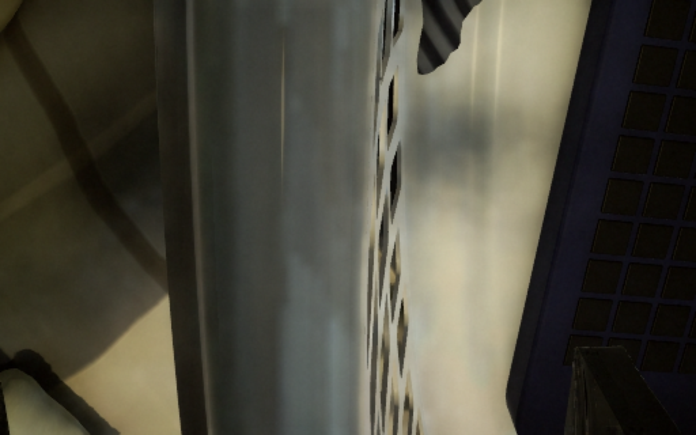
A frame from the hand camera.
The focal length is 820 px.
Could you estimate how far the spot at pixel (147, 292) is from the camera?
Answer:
That's 35.6 centimetres.
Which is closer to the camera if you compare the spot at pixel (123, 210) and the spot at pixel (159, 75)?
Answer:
The spot at pixel (159, 75).
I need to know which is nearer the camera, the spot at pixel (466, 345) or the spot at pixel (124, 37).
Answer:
The spot at pixel (124, 37) is closer.
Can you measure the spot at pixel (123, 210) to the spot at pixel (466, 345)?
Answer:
roughly 17.9 centimetres
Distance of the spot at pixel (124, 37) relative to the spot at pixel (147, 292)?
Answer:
They're about 11.1 centimetres apart.
